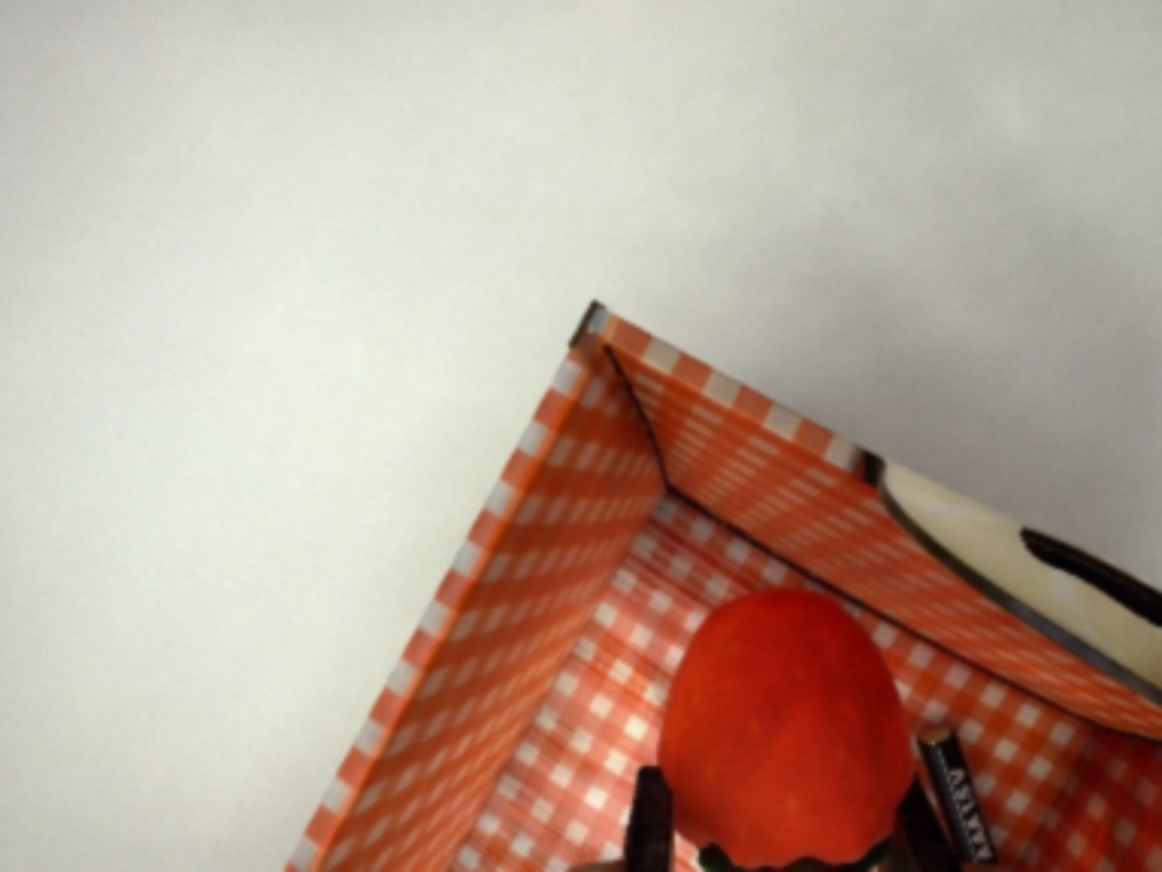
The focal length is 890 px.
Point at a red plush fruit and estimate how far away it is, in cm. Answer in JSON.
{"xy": [754, 785], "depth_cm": 14.9}
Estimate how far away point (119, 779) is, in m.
0.238
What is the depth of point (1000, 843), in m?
0.230
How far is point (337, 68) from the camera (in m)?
0.232
